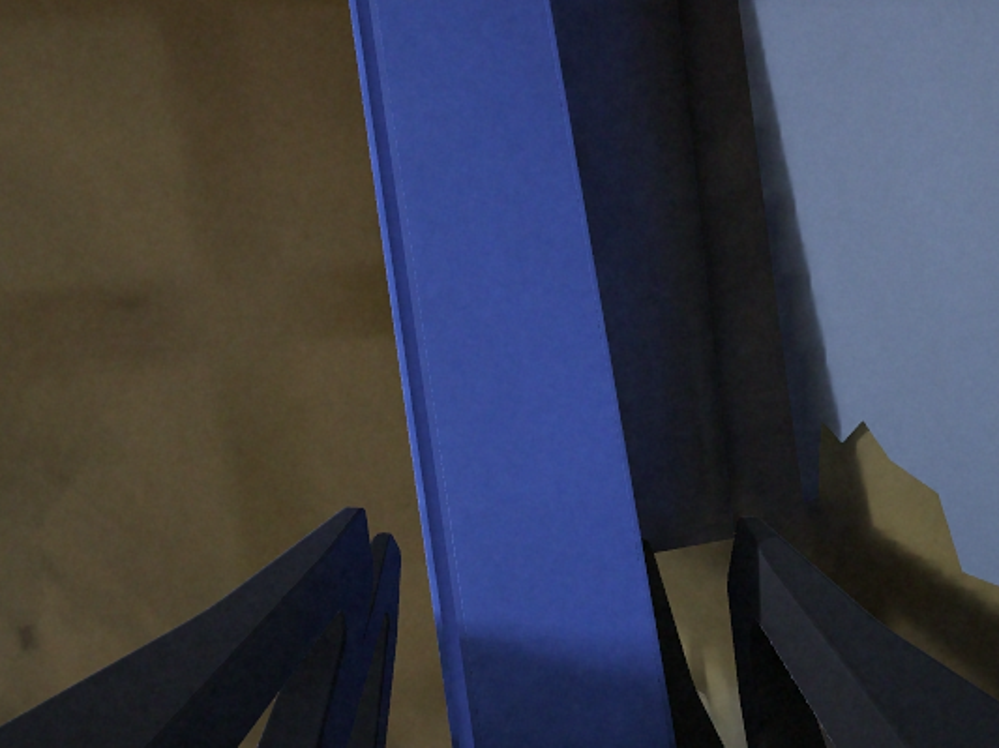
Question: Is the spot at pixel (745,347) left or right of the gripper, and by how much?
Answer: 38 mm right

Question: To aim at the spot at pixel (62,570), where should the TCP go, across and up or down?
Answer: 272 mm left / 226 mm down

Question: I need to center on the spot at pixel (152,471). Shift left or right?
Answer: Left

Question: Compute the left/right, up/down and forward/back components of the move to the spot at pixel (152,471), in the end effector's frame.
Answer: 226 mm left / 183 mm down / 252 mm forward

